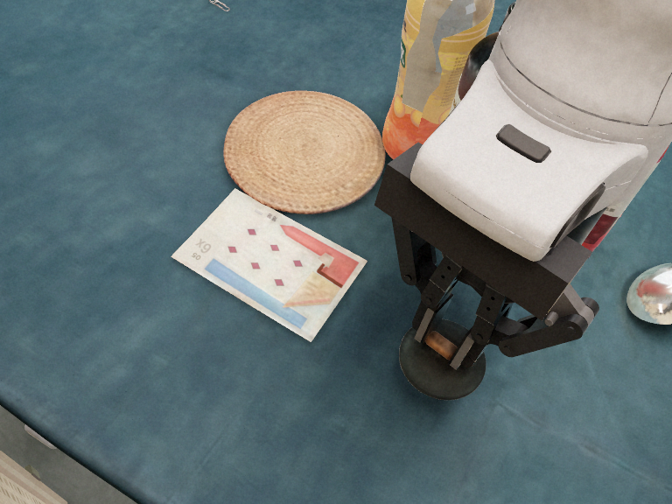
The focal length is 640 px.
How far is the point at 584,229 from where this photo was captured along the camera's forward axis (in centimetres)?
31.0

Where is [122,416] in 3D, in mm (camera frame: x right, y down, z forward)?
(-156, 120, 467)

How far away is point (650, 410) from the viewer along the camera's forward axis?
502mm

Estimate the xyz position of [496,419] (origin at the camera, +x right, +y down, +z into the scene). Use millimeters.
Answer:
(122, 128, 488)

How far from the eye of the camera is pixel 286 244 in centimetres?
56.0

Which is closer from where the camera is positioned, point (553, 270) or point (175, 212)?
point (553, 270)

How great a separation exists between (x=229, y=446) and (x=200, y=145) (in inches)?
11.56

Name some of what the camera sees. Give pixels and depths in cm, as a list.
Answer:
- round woven coaster [332,162]: 61.0 cm

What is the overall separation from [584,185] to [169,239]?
0.39 metres

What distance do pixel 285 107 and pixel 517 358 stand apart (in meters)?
0.33

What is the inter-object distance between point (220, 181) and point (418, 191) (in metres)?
0.35

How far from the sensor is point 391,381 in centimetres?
49.9

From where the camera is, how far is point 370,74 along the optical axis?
2.274 feet

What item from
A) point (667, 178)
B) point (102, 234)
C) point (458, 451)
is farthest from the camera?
point (667, 178)

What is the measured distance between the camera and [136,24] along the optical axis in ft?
2.32

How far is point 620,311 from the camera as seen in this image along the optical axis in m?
0.55

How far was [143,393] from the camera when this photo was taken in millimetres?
478

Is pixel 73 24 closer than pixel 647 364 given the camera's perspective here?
No
